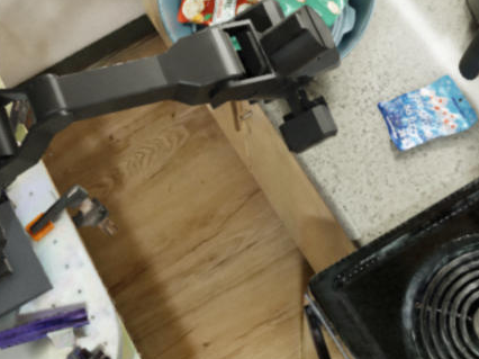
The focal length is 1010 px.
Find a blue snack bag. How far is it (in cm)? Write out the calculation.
Pixel: (412, 126)
Endpoints: (387, 130), (465, 98)
Apparent span = √((465 − 387)² + (130 − 98)²) = 84 px
Actual span ≈ 11.4 cm
Depth = focal length × actual span ÷ apparent span = 1010 × 11.4 ÷ 84 = 137.1 cm
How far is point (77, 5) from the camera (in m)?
2.197
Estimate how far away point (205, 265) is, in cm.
225.4
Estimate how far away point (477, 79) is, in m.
1.419
